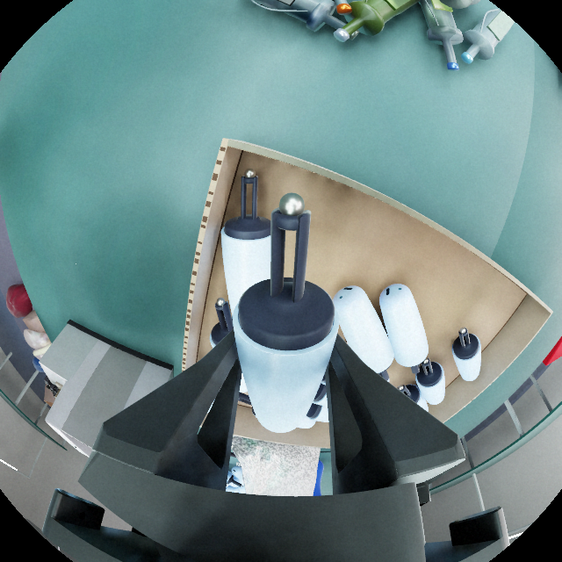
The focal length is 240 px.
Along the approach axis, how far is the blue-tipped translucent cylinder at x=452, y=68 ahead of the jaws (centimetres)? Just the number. 9.2
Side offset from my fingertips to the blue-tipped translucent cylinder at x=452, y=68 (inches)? 4.9 right
